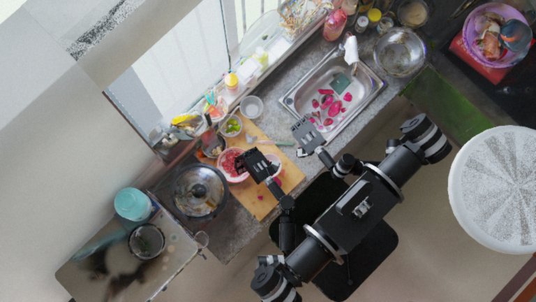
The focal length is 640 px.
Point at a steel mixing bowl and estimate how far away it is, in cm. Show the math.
Location: (400, 61)
Edges: (372, 51), (426, 51)
Size in pixels = 426 − 372 = 54 px
Actual size ≈ 28.4 cm
Depth = focal length × actual size / size in pixels = 640 × 28.4 / 54 = 336.6 cm
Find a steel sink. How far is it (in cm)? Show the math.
Location: (366, 91)
Edges: (309, 69), (356, 115)
Size in pixels = √((356 − 309)² + (115 − 69)²) = 66 px
Actual size ≈ 35.1 cm
Depth = focal length × actual size / size in pixels = 640 × 35.1 / 66 = 340.4 cm
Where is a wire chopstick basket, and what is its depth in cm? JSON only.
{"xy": [299, 29], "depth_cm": 320.3}
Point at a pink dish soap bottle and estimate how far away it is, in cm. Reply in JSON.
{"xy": [333, 20], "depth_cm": 326.8}
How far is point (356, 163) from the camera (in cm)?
294.6
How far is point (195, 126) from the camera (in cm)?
320.1
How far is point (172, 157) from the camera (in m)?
3.134
